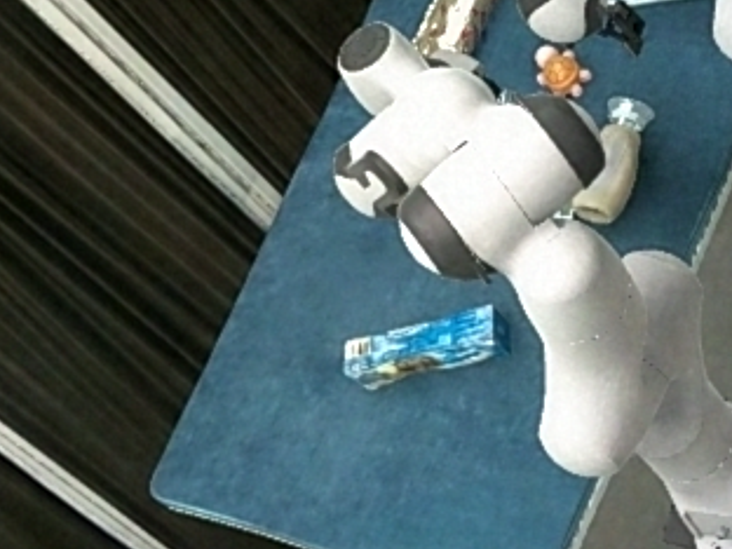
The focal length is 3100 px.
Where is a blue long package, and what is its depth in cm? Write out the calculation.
Location: (479, 327)
Opposite edges: (345, 368), (508, 327)
Apparent span = sqrt((508 - 345)^2 + (368 - 327)^2) = 168 px
Real span: about 21.1 cm
Distance from the camera = focal length * real span / apparent span = 3100 * 21.1 / 168 = 389.3 cm
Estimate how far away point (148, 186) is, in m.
4.026
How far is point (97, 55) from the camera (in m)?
3.897
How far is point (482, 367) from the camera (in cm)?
380.4
